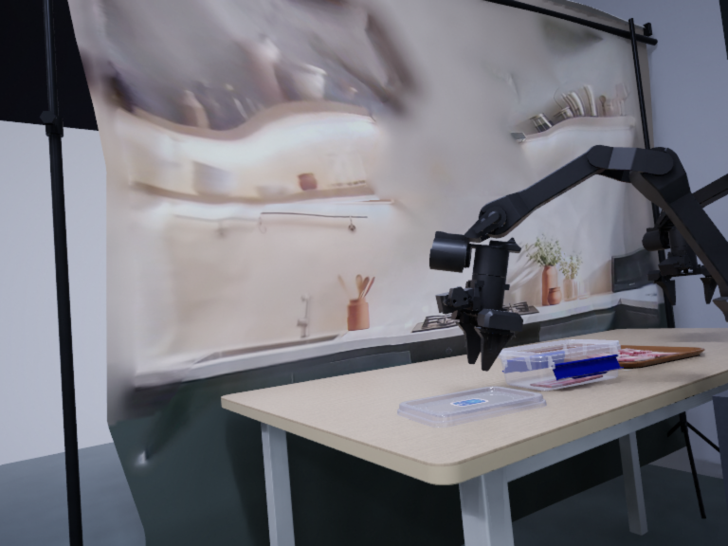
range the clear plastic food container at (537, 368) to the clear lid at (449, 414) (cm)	27
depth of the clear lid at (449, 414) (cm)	73
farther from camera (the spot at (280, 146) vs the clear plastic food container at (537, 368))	spot at (280, 146)
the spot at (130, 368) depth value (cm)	116
